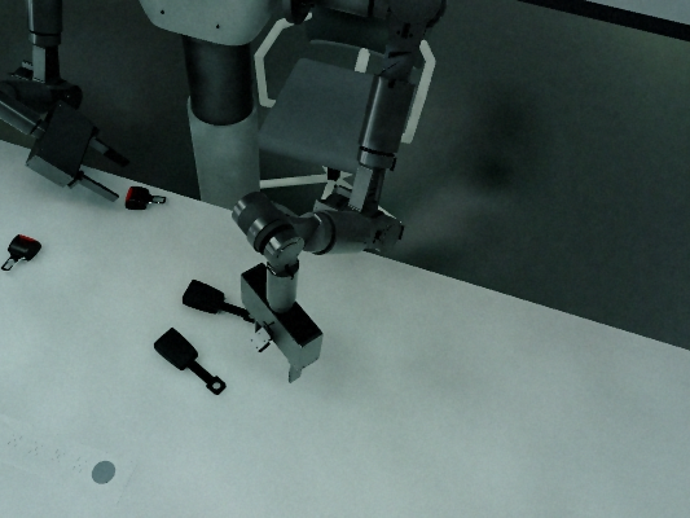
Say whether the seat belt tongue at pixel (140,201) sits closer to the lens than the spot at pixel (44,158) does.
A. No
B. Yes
A. No
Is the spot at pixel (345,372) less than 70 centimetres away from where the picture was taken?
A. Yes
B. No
B. No
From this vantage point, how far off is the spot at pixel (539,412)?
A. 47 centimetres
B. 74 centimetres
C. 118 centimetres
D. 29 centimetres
C. 118 centimetres
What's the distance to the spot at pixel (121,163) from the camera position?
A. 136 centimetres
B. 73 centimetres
A. 136 centimetres
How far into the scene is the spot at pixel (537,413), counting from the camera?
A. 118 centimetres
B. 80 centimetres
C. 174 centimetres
A. 118 centimetres
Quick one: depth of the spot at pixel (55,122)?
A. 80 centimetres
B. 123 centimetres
B. 123 centimetres
